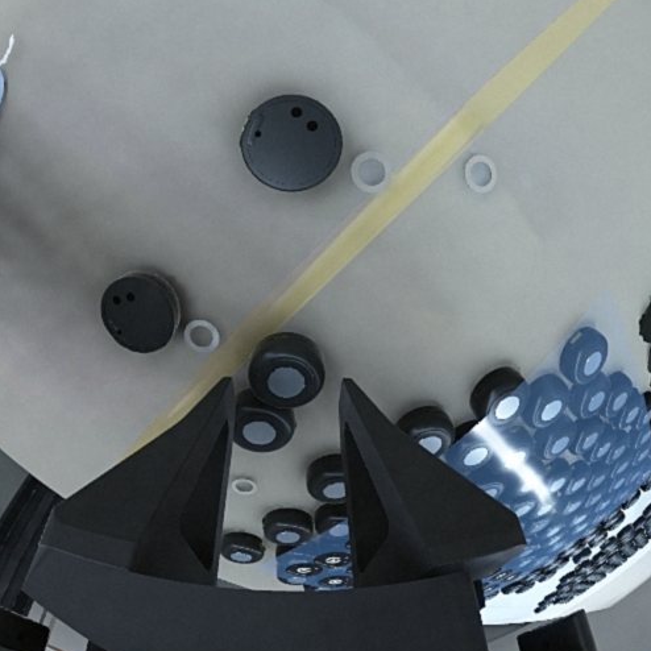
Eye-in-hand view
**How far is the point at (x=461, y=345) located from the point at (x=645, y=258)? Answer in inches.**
5.0 inches

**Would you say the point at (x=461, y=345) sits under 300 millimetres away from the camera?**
yes

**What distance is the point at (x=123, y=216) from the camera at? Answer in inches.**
4.1 inches

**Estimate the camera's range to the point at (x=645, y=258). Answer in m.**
0.130 metres

